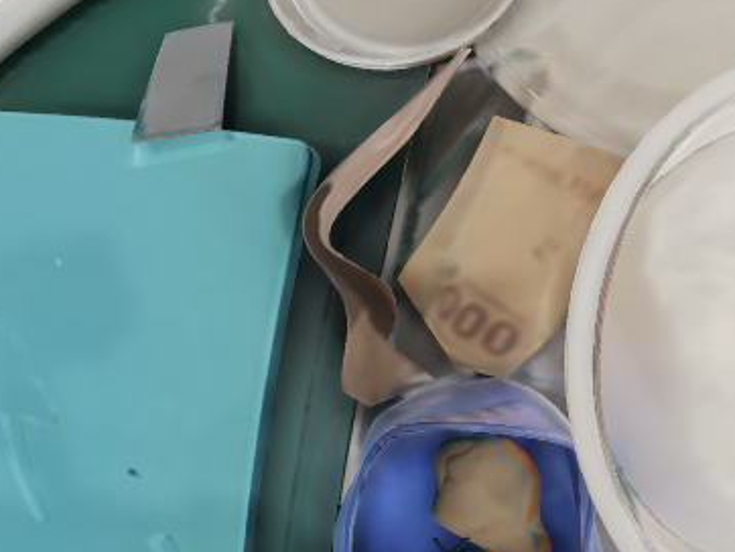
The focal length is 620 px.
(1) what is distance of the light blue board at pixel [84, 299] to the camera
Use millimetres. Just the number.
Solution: 163
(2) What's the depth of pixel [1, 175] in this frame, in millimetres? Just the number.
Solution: 171
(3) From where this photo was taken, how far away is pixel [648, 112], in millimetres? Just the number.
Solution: 146
